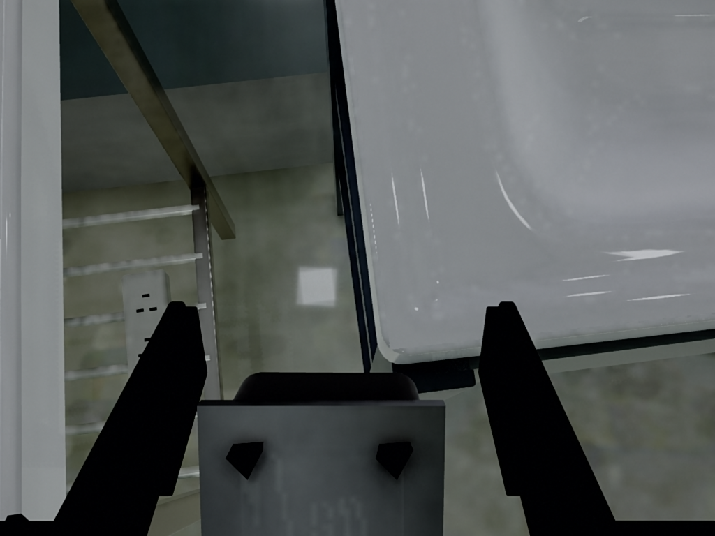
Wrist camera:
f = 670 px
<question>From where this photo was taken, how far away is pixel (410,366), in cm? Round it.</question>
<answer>Approximately 33 cm.</answer>
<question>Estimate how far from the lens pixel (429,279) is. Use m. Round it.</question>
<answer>Approximately 0.31 m.</answer>
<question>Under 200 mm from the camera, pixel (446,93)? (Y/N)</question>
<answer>N.</answer>
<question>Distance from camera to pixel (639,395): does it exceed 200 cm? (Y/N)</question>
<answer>N.</answer>
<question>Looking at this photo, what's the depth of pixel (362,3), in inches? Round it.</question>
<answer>Approximately 13 in.</answer>
